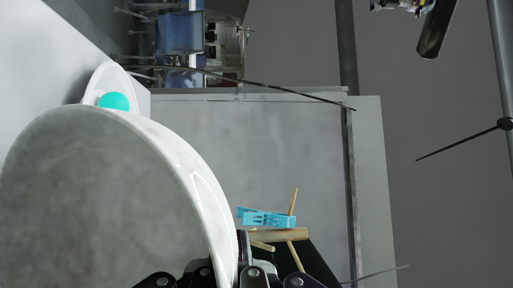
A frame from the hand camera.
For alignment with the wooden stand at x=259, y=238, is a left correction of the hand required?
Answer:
no
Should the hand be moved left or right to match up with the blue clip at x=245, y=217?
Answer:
right
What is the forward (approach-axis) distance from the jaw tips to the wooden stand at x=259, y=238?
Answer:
33.5cm
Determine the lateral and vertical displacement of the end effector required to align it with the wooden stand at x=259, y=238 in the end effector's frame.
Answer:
5.2cm to the right, 18.6cm down
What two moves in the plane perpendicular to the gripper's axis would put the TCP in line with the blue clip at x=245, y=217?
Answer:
2.6cm to the right, 13.7cm down
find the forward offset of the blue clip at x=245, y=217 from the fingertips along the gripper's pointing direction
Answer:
32.1cm
